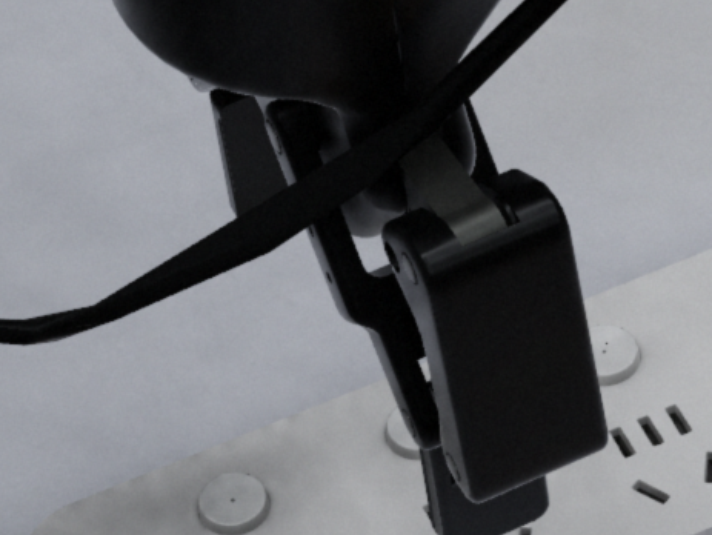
Is the point at x=442, y=503 farther from the camera than the point at x=660, y=156, or is it the other way around? Reply in plain English.
=> It's the point at x=660, y=156.
What distance is the point at x=57, y=358 from the camera at? Reply in plain English.
=> 40.1 inches, roughly.
Work out how far the point at x=142, y=243 is from the camera's viewpoint. Reply in plain English.
=> Maybe 40.8 inches.
